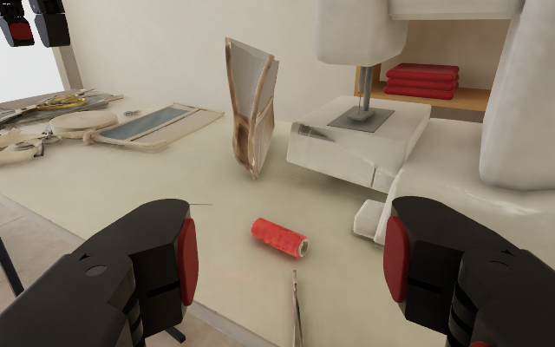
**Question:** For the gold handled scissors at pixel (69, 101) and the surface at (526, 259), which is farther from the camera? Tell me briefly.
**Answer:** The gold handled scissors at pixel (69, 101) is the more distant one.

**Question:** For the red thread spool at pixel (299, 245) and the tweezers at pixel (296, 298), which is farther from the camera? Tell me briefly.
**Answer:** The red thread spool is the more distant one.

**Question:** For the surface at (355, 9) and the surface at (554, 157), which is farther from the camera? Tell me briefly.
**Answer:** The surface at (355, 9) is the more distant one.

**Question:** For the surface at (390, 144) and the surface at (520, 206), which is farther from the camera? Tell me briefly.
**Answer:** The surface at (390, 144) is the more distant one.

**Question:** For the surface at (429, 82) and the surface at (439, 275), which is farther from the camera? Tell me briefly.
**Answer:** The surface at (429, 82) is the more distant one.

